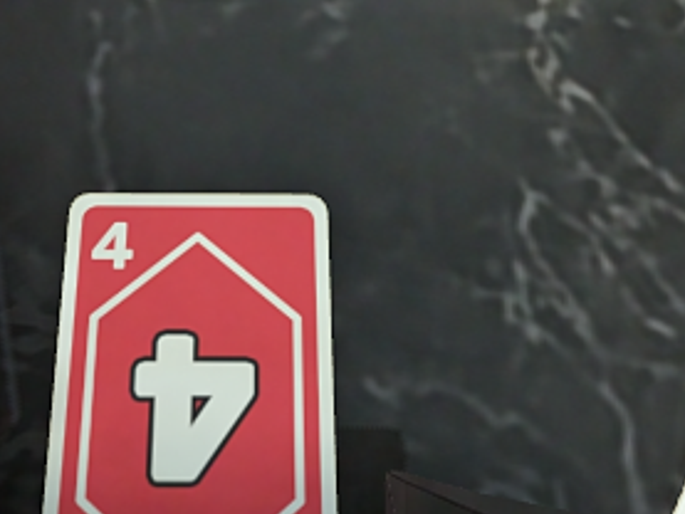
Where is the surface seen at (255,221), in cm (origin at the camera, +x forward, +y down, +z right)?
(15.2, -0.8, -2.0)

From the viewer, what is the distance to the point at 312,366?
0.488 ft

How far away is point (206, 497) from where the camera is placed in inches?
5.59

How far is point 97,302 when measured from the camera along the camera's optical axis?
0.144 metres

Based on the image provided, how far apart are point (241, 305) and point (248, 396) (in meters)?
0.018

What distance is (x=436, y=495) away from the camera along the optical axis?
10.7 cm

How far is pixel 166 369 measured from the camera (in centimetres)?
14.5

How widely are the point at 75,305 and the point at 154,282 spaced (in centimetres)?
1.7

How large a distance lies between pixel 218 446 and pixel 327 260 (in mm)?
43

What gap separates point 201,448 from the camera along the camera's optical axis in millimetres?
143

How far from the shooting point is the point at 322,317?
151mm

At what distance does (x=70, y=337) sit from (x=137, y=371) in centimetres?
1.6

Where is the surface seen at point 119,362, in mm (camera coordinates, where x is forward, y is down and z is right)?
(143, 21, -46)

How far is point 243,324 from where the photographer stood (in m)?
0.148
